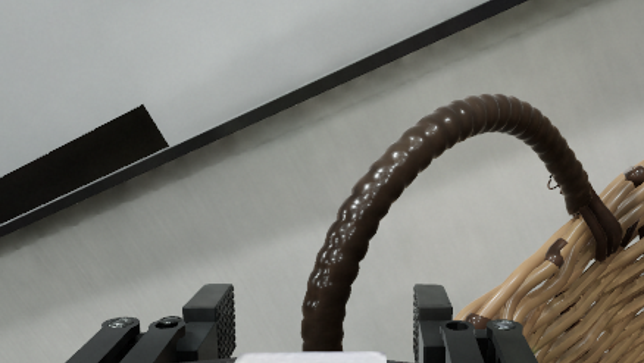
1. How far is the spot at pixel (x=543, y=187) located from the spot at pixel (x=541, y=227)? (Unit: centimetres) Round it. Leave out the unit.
4
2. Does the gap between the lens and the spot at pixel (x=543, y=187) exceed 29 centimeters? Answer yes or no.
Yes.
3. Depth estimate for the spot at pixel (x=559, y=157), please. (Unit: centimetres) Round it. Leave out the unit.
21
